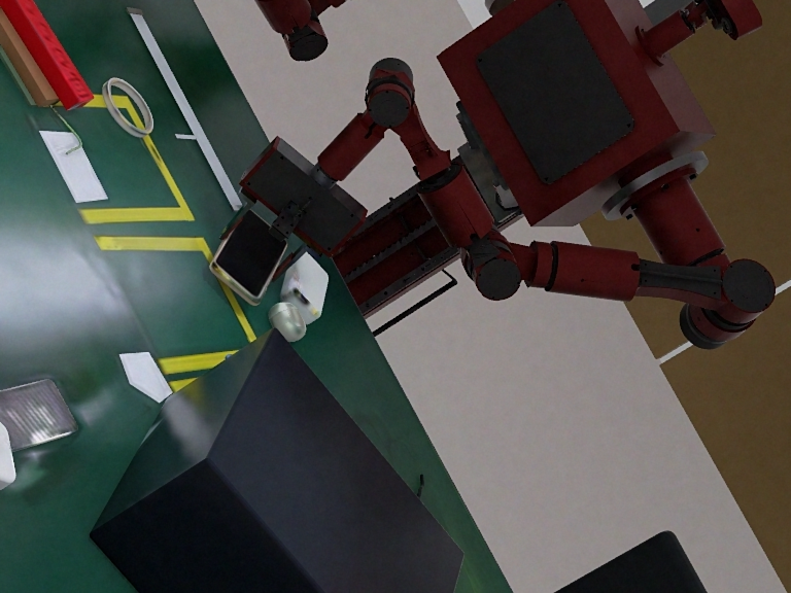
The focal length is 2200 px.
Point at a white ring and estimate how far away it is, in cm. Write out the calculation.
Position in the image: (118, 82)
Edge pixels: (108, 81), (148, 134)
Size in pixels = √((148 − 108)² + (134 − 81)²) = 66 px
Actual size ≈ 9.0 cm
Distance = focal length × actual size / size in pixels = 2200 × 9.0 / 66 = 300.0 cm
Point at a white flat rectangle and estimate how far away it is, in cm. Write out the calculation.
Position in the image: (86, 176)
Edge pixels: (56, 131), (92, 200)
Size in pixels = √((92 − 56)² + (200 − 131)²) = 78 px
Actual size ≈ 10.3 cm
Distance = focal length × actual size / size in pixels = 2200 × 10.3 / 78 = 290.5 cm
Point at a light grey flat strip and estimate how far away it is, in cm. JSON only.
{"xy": [160, 59], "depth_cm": 318.8}
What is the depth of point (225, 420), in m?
2.423
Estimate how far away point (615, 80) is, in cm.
322.8
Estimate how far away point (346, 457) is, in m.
2.601
